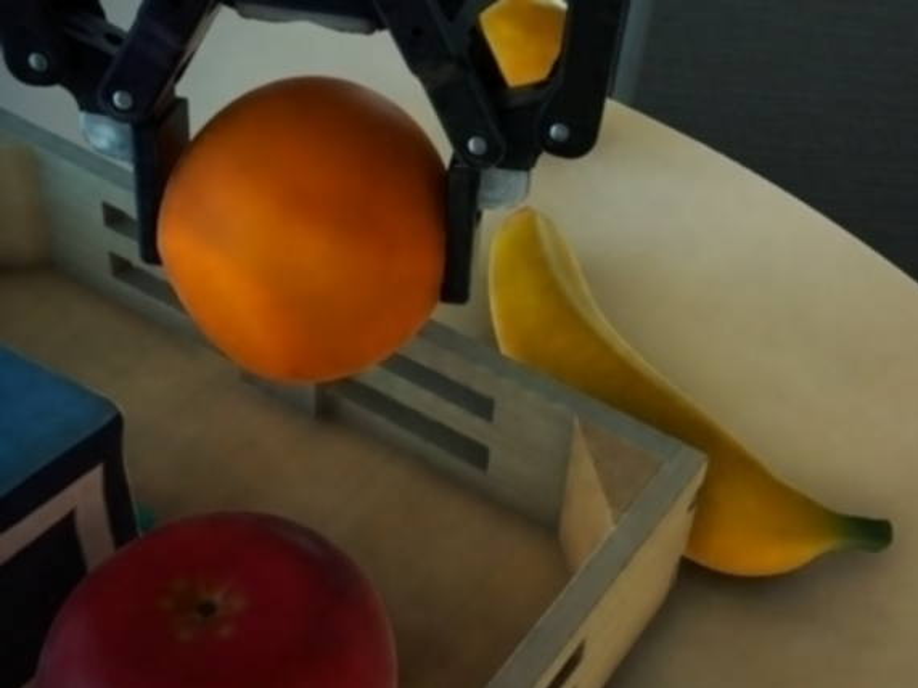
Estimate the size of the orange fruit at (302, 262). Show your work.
Real size ≈ 7.2 cm
Endpoints: (302, 75), (302, 382)
Apparent size = 382 − 75 = 307 px
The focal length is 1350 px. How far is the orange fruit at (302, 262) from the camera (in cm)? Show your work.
Depth = focal length × real size / apparent size = 1350 × 7.2 / 307 = 31.7 cm
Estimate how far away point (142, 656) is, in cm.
26.8
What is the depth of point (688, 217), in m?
0.54
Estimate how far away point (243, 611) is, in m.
0.28
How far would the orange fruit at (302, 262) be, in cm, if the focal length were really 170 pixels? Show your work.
Depth = focal length × real size / apparent size = 170 × 7.2 / 307 = 4.0 cm
